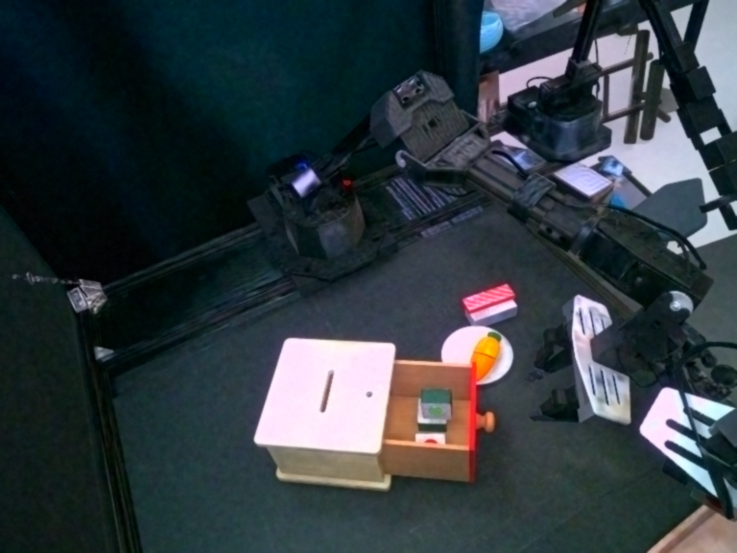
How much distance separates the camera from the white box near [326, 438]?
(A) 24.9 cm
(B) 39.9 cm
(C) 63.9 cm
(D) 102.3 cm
C
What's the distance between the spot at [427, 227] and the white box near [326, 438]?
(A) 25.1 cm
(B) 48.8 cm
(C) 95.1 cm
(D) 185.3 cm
B
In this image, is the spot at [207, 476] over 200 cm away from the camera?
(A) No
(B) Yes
A
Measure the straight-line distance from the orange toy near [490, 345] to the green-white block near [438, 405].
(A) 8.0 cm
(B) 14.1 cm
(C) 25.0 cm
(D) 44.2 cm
B
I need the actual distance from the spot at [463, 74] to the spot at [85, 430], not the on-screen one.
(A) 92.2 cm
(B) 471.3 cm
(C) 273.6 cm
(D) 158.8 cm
A
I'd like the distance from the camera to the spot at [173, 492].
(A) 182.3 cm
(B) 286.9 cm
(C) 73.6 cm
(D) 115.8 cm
C
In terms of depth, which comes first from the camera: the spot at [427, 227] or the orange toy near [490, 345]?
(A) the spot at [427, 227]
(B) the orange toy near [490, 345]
B
